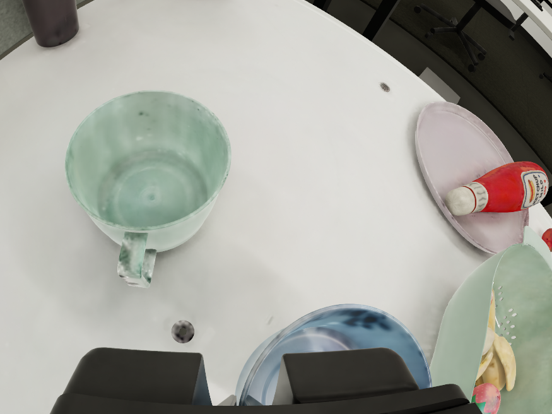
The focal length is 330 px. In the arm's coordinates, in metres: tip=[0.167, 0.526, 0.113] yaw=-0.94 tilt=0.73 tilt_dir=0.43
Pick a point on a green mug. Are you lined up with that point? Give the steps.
Green mug: at (182, 167)
Where the gripper would land if lowered straight down: (213, 377)
Offset right in the image ≈ -0.036 m
Offset up in the image ≈ 0.202 m
Image right, in the arm's axes = (cos(yaw), sin(yaw)) = (cos(-0.94), sin(-0.94)) = (0.590, -0.808)
Image up, in the arm's axes = (-sin(yaw), cos(yaw)) = (0.808, 0.590)
Move = offset right × image right + offset up × image up = -0.036 × (0.590, -0.808) + 0.202 × (0.808, 0.590) = (0.142, 0.148) m
New position = tip + move = (0.167, 0.526) + (0.142, 0.148) = (0.309, 0.674) m
Distance to move = √(0.142² + 0.148²) = 0.205 m
Lined up (within 0.02 m)? 0.205 ≥ 0.02, so no
